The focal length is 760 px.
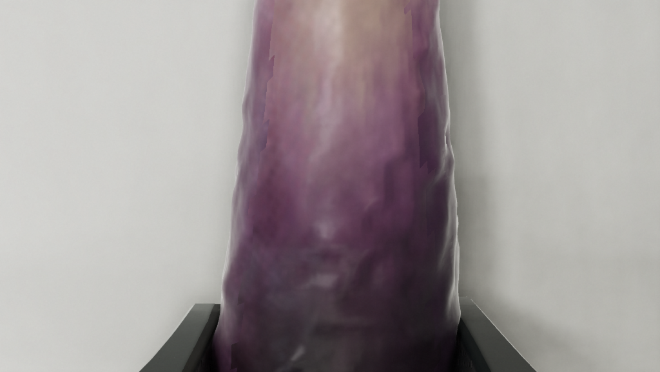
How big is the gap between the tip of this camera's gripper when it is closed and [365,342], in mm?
38

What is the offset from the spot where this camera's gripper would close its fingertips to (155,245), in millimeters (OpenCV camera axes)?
(-38, -20, 11)

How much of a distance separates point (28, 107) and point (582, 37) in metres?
0.115

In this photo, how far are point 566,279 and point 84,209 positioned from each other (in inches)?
4.18

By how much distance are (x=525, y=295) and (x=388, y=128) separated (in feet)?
0.239

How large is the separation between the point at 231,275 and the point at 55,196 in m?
0.057

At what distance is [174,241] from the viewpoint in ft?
0.539

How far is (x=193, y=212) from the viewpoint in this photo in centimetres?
16.2

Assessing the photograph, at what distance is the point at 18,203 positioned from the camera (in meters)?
0.162

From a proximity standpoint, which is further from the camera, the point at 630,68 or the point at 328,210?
the point at 630,68

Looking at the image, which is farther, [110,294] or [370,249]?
[110,294]

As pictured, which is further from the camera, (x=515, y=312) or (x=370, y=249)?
(x=515, y=312)

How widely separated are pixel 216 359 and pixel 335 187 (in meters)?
0.039

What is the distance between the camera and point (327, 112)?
4.44 inches

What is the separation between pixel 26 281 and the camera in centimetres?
16.6

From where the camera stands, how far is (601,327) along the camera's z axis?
171mm

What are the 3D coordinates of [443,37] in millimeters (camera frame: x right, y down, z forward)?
(23, -30, 153)

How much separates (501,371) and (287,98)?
0.178 ft

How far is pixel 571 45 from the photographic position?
154 millimetres

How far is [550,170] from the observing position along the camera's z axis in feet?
0.528

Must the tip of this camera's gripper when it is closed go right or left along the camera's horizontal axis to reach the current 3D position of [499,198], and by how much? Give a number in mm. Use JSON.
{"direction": "right", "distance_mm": 36}

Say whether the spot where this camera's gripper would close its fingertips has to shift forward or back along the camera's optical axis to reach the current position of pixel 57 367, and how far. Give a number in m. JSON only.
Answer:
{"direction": "forward", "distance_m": 0.019}

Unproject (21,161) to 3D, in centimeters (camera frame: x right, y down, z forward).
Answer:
(-6.5, -0.5, 15.9)

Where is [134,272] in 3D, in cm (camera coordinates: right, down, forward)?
(-4.3, 1.9, 16.6)

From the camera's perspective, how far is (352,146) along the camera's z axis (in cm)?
11.3
